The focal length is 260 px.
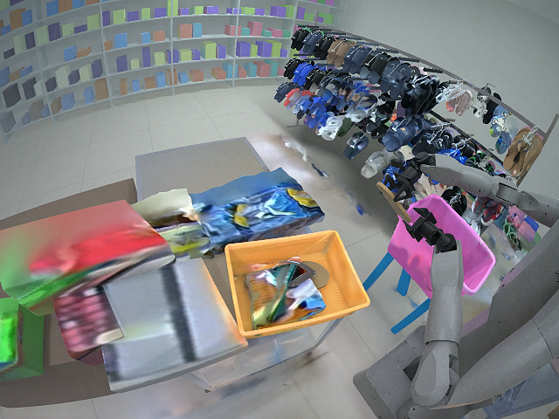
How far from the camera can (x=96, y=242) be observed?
0.59 meters

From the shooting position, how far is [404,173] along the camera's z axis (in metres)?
0.91

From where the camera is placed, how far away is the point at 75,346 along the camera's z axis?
0.45 metres

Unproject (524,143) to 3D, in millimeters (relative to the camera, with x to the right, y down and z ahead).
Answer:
(1373, -370, 950)

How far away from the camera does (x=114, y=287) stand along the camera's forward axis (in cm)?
60.6

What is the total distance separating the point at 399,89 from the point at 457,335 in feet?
5.30

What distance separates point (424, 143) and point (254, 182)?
4.073 ft

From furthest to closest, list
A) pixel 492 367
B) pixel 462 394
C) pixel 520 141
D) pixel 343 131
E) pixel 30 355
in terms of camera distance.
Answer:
pixel 343 131 → pixel 520 141 → pixel 30 355 → pixel 462 394 → pixel 492 367

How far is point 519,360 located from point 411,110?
1.56 meters

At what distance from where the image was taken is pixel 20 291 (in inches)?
17.23

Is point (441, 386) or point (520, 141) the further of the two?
point (520, 141)

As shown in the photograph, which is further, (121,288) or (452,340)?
(121,288)

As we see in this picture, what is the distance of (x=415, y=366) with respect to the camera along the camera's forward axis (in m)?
0.95

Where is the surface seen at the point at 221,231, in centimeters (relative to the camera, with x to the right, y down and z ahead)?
(-18.7, 7.2, 81.7)

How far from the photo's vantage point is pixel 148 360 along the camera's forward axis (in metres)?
0.49

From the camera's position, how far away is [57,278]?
1.621 feet

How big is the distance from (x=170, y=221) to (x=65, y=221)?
1.173ft
